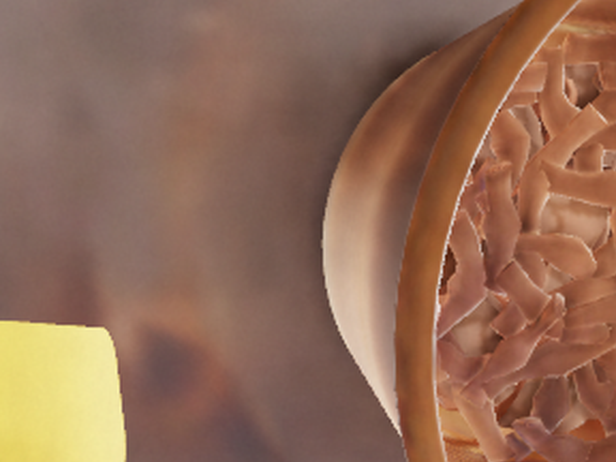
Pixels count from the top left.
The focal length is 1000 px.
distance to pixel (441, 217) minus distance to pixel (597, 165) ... -17 cm.
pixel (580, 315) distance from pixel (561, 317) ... 1 cm.
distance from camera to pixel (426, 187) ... 24 cm.
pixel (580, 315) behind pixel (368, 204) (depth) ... 6 cm.
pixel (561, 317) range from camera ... 41 cm.
